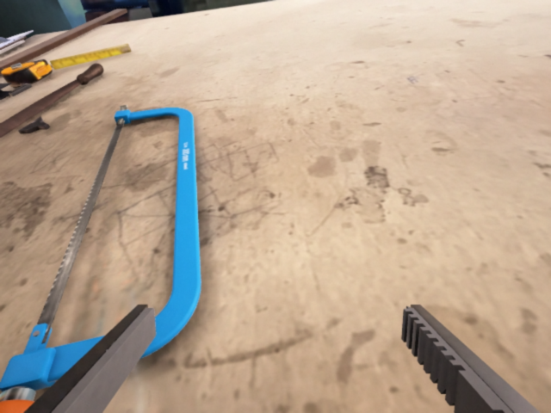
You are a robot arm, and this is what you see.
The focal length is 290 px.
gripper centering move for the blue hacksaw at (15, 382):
Left: 0.138 m, down: 0.056 m.
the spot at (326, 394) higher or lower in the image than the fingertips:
Lower.
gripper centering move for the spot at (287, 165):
Right: 0.012 m, up: 0.056 m.
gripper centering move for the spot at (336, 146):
Right: 0.065 m, up: 0.077 m.
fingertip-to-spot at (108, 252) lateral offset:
Left: 0.141 m.
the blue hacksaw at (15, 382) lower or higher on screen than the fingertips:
Lower.
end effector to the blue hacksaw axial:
0.036 m.
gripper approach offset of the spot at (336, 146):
0.223 m.
